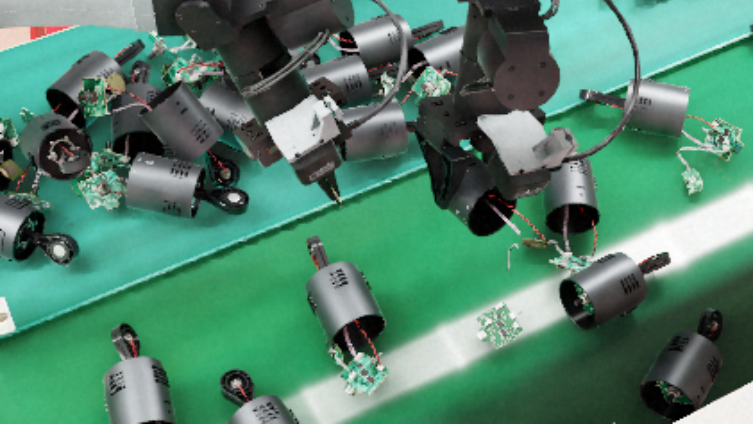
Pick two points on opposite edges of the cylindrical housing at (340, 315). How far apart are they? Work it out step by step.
Real span: about 5.5 cm
Edge pixels: (320, 324), (375, 302)
Span in pixels = sqrt((375 - 320)^2 + (324 - 302)^2) = 59 px
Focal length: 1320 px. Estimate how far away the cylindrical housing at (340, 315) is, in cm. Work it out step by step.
Distance from the camera = focal length * real span / span in pixels = 1320 * 5.5 / 59 = 123.1 cm
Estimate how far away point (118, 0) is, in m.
1.107
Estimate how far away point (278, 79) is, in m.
1.156
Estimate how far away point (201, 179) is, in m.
1.325
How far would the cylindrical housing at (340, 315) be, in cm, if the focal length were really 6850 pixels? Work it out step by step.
Distance from the camera = focal length * real span / span in pixels = 6850 * 5.5 / 59 = 638.6 cm
